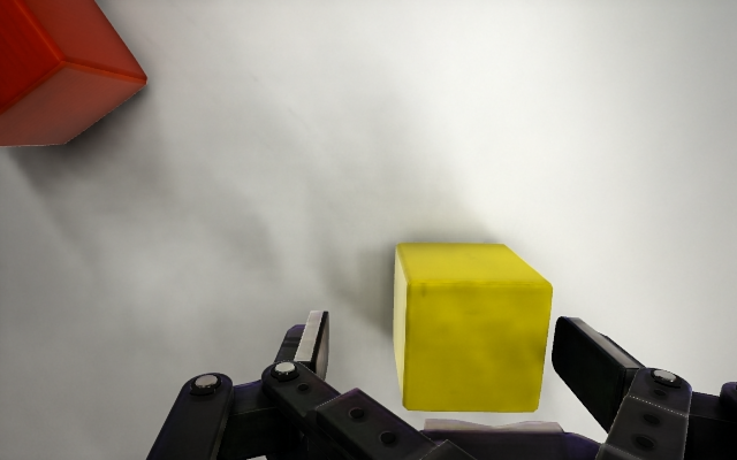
- tool tip to pixel 561,179: 8 centimeters
- Euclidean distance to pixel 460,13 from fingertips: 12 centimeters
- sideways and up-down fingertip shift to pixel 630,96: 8 centimeters to the right / 9 centimeters up
- axial distance tip to pixel 630,96: 2 centimeters
